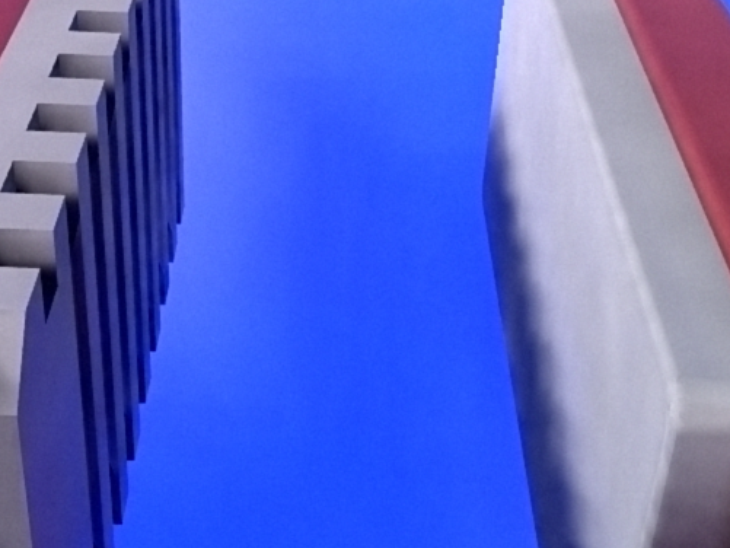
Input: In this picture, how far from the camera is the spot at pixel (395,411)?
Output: Its depth is about 13.7 centimetres.
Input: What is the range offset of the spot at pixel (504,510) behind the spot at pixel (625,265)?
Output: It's 9.0 centimetres deeper.
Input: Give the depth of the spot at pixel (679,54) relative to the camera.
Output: The spot at pixel (679,54) sits about 5.3 centimetres away.
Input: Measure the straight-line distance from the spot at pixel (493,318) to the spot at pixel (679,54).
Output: I'd say 8.4 centimetres.
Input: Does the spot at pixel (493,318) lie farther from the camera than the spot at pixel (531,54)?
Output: yes
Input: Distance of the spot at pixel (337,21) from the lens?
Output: Maybe 14.6 centimetres.
